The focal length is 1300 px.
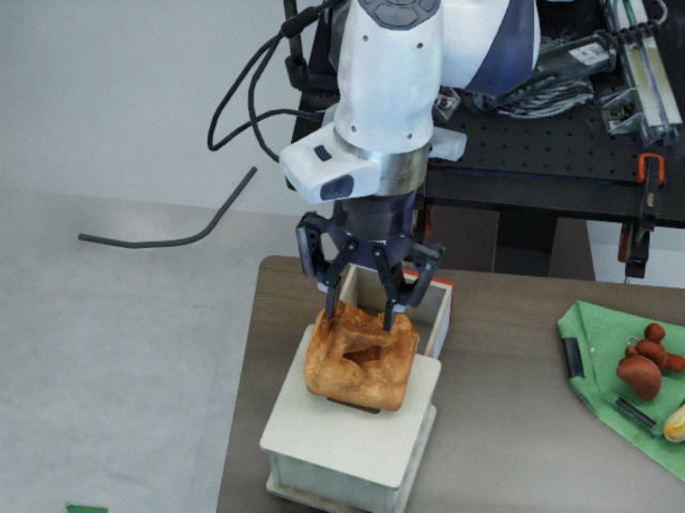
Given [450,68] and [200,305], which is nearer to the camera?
[450,68]

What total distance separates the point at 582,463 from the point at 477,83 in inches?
18.31

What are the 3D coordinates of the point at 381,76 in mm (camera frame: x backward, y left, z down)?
(-1064, -32, -148)

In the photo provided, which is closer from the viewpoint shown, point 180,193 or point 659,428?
point 659,428

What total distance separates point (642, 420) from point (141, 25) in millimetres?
1683

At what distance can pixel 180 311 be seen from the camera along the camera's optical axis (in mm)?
2351

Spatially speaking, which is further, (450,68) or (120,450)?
(120,450)

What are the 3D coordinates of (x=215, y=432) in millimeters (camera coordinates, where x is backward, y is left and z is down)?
(-2213, 216, 300)

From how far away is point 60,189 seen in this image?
2.513m

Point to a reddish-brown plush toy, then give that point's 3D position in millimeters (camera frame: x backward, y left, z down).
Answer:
[642,376], at (-1390, -321, 129)

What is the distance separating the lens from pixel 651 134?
5.017 ft

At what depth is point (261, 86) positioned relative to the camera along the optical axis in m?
2.649

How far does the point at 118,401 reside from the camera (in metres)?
2.251

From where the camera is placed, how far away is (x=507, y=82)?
115.1cm

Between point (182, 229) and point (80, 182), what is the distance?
0.774ft

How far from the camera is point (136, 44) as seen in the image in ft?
8.932

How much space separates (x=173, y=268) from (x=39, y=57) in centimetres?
62.4

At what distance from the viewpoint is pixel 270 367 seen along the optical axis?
4.820ft
